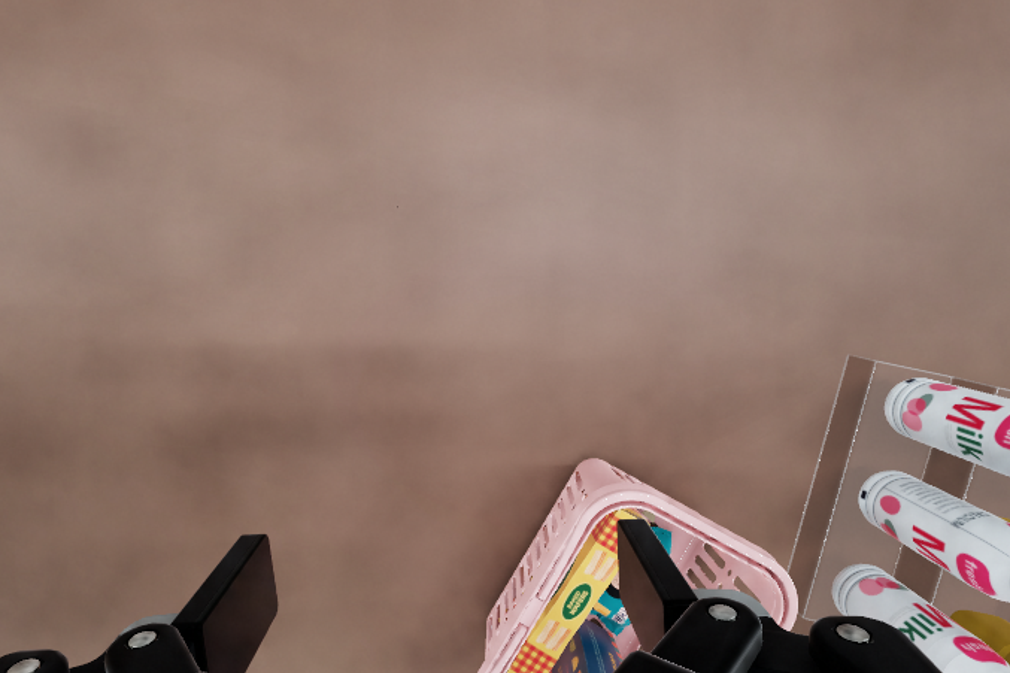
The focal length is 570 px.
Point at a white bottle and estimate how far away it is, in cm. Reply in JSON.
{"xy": [939, 414], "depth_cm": 50.9}
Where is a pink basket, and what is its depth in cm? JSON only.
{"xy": [502, 645], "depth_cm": 49.9}
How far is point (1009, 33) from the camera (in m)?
0.582
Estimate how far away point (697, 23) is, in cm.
58.8
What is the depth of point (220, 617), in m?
0.119
